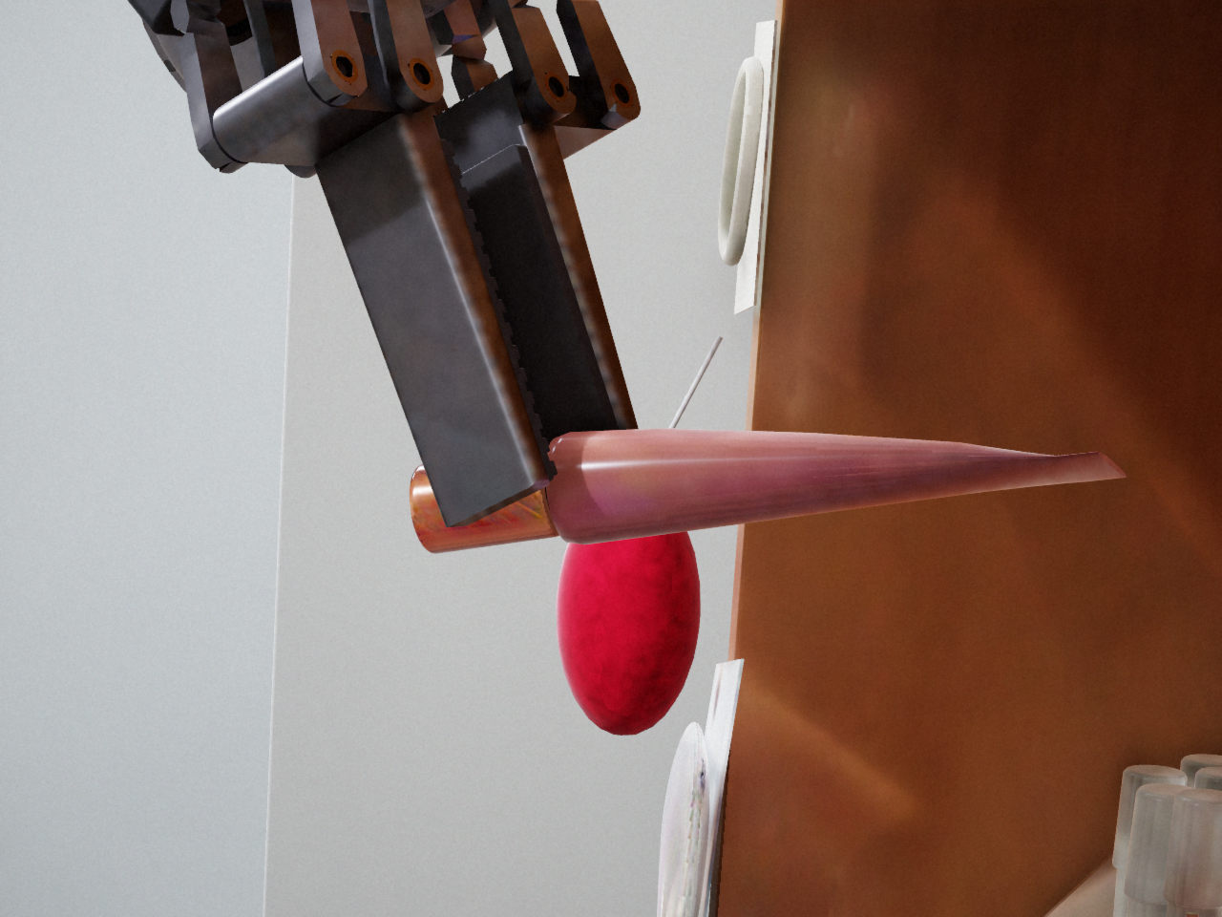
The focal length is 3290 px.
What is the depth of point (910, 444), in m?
0.539
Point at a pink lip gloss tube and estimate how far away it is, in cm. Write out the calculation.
Location: (615, 478)
Edge pixels: (545, 489), (1112, 461)
Size in the image = √((1112 − 545)² + (489 − 461)²) = 568 px
True size ≈ 9.6 cm
Distance = focal length × true size ÷ size in the image = 3290 × 9.6 ÷ 568 = 55.6 cm
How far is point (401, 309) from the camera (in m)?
0.559
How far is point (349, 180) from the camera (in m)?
0.563
